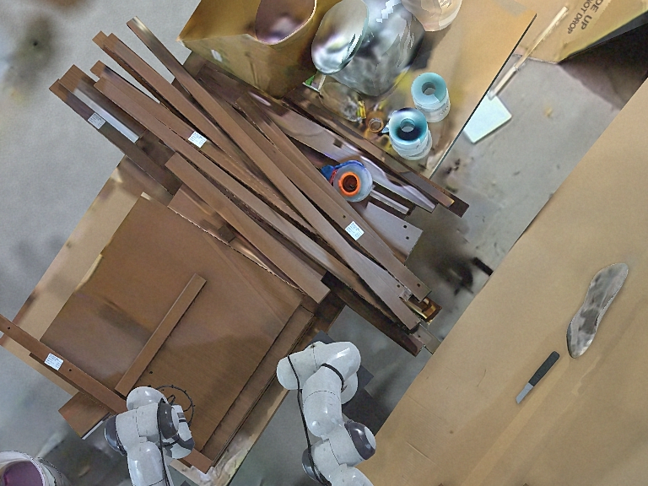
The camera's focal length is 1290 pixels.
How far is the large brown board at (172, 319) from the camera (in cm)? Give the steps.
True size: about 73.1 cm
Edge pixels: (92, 265), (253, 374)
Size in the image = sqrt((253 - 92)^2 + (374 - 265)^2) = 194 px
Depth = focal length * true size / size in the image = 1290 * 73.1 / 194 = 486.1 cm
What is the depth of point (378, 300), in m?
4.450
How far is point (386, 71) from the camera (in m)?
4.756
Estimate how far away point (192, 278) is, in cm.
459.9
